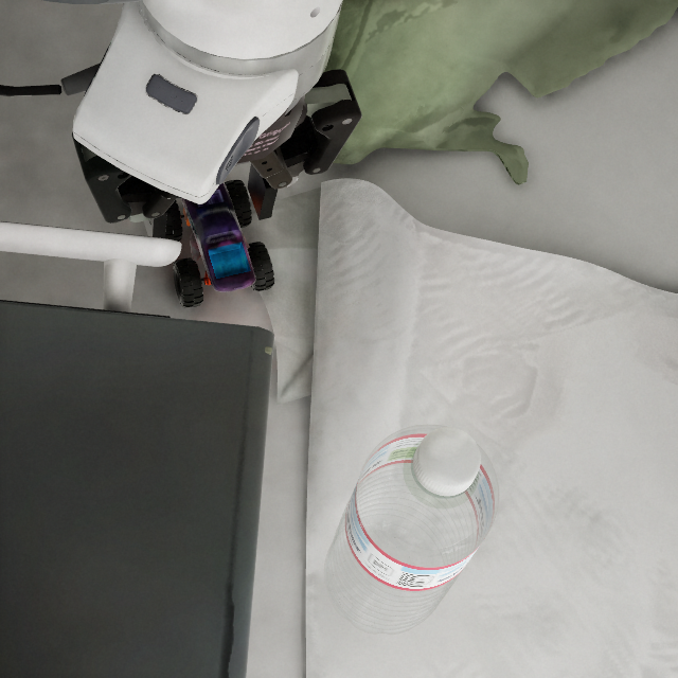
(1) What's the depth to the water bottle at [392, 513], in millimeters? Tell me briefly.
Solution: 697 mm from the camera.
(2) Need depth of the surface at [298, 559] from the camera. Use millimeters. Tell me briefly.
Solution: Somewhere near 856 mm.
(3) Tell me if the surface at [188, 237] is beyond 500 mm from the camera. Write 1 for yes and 0 for no.
Solution: 1
(4) Between the surface at [42, 477] and the surface at [462, 308], which is nearer the lens? Tell me briefly.
Solution: Going with the surface at [42, 477].
(5) From where this photo was taken, how far away is the surface at [594, 393], in millimeters? Tell me briefly.
Solution: Somewhere near 898 mm.
